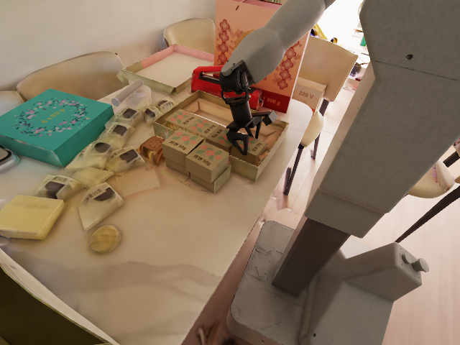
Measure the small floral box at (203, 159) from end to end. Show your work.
Actual size ≈ 10.5 cm
Endpoints: (190, 152), (223, 170)
Apparent size = √((223 - 190)² + (170 - 152)²) = 38 px
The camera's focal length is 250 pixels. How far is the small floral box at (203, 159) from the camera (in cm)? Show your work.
Distance from the camera = focal length · actual size / apparent size = 250 · 10.5 / 38 = 69.1 cm
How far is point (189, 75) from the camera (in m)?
1.232
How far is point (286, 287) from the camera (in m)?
1.022
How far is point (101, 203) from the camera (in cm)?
64.4
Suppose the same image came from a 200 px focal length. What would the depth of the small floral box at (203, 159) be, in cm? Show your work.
Distance from the camera = focal length · actual size / apparent size = 200 · 10.5 / 38 = 55.3 cm
